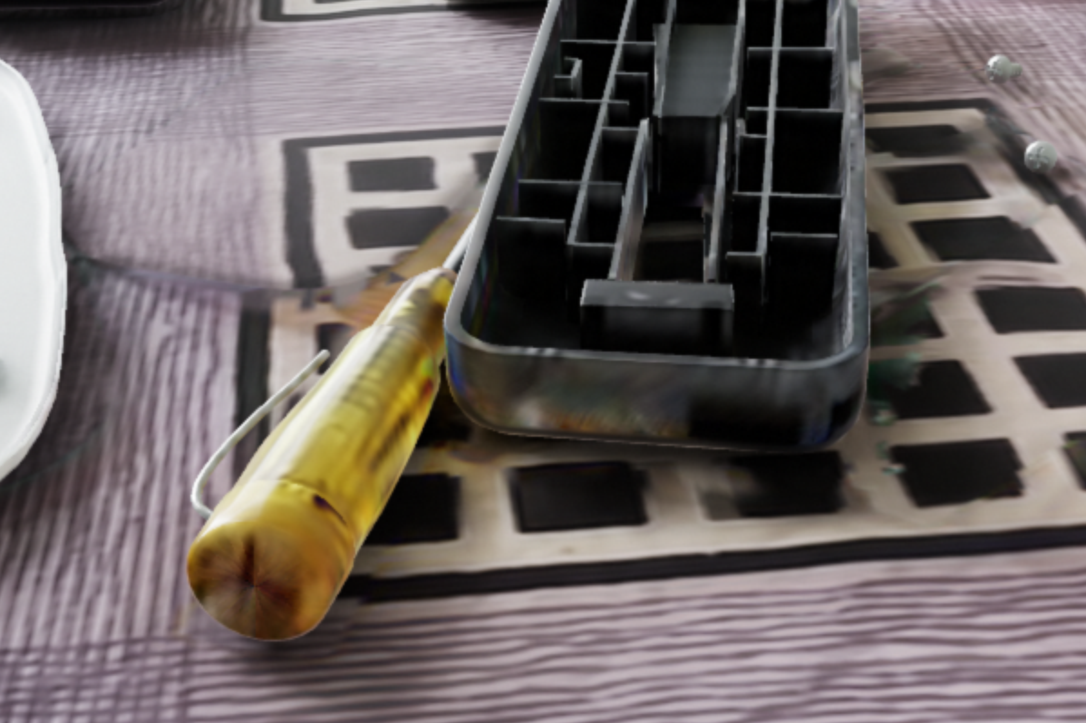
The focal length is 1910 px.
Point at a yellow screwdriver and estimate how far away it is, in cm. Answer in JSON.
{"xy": [300, 564], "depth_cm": 19.1}
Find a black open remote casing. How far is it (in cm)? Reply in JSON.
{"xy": [755, 73], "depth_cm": 30.1}
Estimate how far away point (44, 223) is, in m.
0.28
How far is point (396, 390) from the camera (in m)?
0.22
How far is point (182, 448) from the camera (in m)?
0.23
